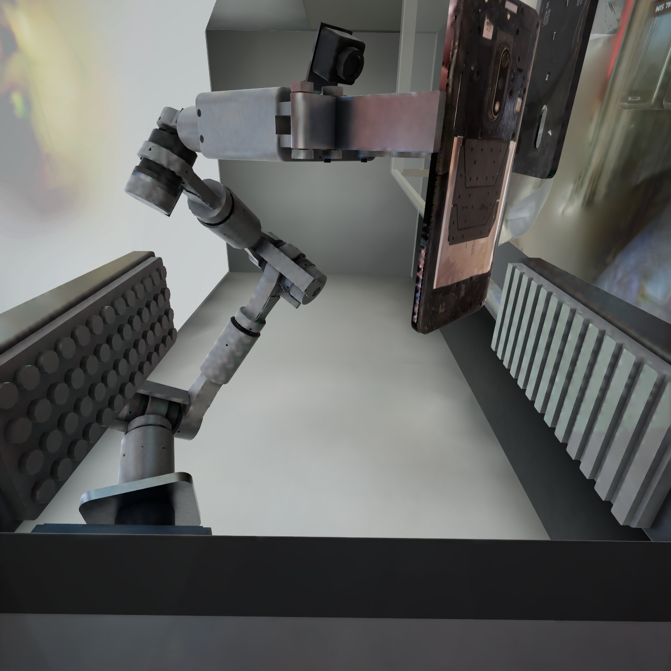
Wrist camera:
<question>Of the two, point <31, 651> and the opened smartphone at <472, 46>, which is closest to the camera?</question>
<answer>It looks like point <31, 651> is nearer.</answer>
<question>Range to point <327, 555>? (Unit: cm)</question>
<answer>Roughly 2.6 centimeters.</answer>
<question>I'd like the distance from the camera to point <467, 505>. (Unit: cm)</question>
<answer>Approximately 183.9 centimeters.</answer>
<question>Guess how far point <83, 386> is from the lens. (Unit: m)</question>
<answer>It's 0.064 meters away.</answer>
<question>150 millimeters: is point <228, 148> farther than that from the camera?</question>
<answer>Yes.</answer>
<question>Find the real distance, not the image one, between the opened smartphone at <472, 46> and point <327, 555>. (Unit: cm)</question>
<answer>Close to 20.5 centimeters.</answer>
